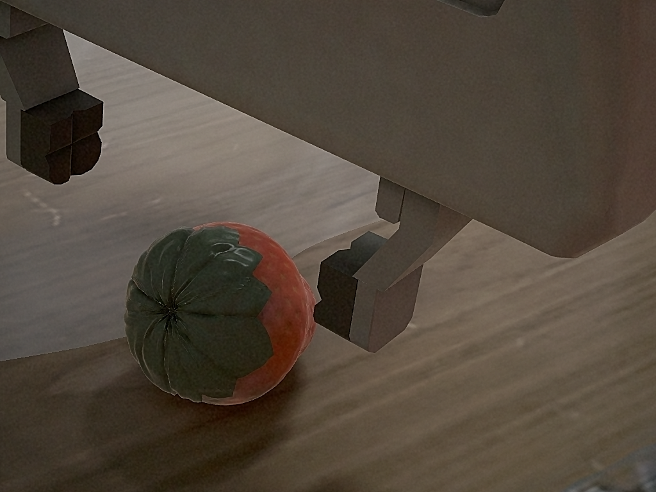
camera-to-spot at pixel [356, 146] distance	10.7 in
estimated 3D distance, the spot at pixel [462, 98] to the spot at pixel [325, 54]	1.1 in
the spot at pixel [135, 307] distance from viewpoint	13.0 in
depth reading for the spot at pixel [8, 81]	13.2 in
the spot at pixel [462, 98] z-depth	9.9 in
